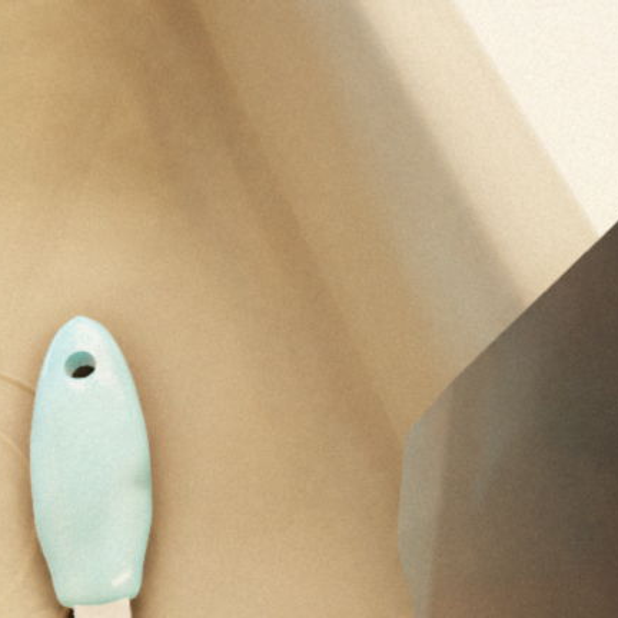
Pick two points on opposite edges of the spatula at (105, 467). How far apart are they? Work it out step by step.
Physical span ~ 2.0 cm
Endpoints: (30, 467), (150, 467)
Span in pixels = 150 - 30 = 120 px
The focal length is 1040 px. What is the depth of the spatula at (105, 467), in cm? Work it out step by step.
Distance from the camera = focal length * physical span / span in pixels = 1040 * 2.0 / 120 = 17.3 cm
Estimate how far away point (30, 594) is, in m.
0.17
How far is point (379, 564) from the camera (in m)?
0.17
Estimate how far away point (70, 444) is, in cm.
17.2
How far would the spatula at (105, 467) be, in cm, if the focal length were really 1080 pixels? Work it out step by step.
Distance from the camera = focal length * physical span / span in pixels = 1080 * 2.0 / 120 = 18.0 cm
